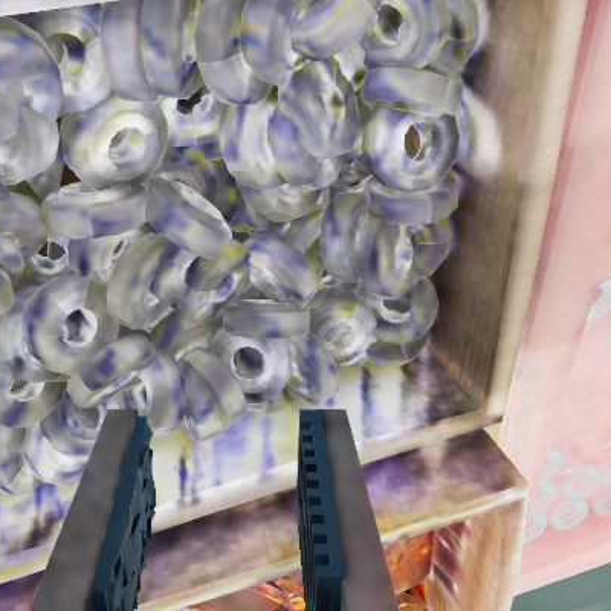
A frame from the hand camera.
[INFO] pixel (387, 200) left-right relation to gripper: right
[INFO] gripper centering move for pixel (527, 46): 0.056 meters to the right / 0.075 meters up
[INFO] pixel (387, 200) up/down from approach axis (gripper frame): 0.040 meters up
